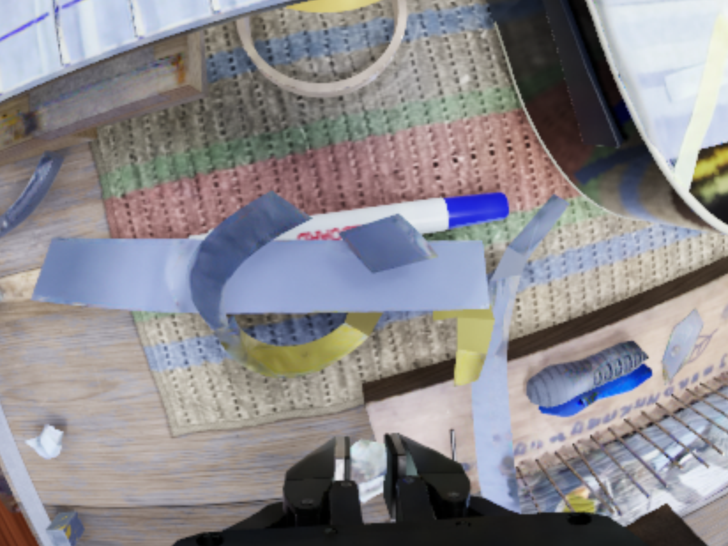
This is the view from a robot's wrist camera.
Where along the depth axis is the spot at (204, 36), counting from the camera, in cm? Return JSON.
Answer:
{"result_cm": 21.8}
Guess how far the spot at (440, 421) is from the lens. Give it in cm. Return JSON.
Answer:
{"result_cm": 23.8}
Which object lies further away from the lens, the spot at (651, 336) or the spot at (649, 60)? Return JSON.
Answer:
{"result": "spot at (651, 336)"}
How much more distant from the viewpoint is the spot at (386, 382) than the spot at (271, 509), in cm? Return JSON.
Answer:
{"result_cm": 12.0}
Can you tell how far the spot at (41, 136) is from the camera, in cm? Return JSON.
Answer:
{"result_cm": 15.5}
